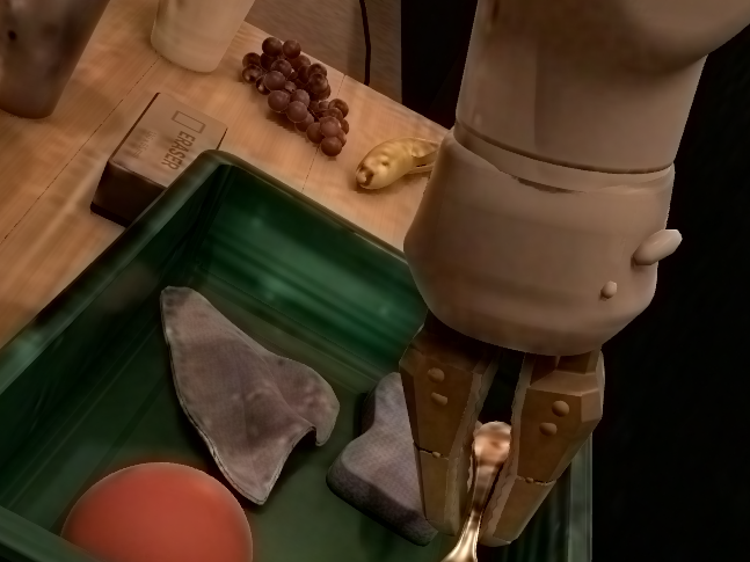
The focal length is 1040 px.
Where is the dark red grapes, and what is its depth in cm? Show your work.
Pixel: (282, 93)
Endpoints: (261, 54), (347, 133)
Apparent size = sqrt((347 - 261)**2 + (133 - 54)**2) = 117 px
True size ~ 10.3 cm
Distance from the camera = focal length * true size / apparent size = 1040 * 10.3 / 117 = 91.6 cm
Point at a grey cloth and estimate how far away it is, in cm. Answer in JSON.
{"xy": [227, 378], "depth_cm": 55.3}
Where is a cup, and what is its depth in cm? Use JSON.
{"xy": [37, 2], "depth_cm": 62.7}
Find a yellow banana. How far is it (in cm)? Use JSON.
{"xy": [369, 172], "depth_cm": 83.0}
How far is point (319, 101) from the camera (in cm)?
95.1
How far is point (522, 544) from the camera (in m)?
0.527
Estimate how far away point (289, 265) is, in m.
0.624
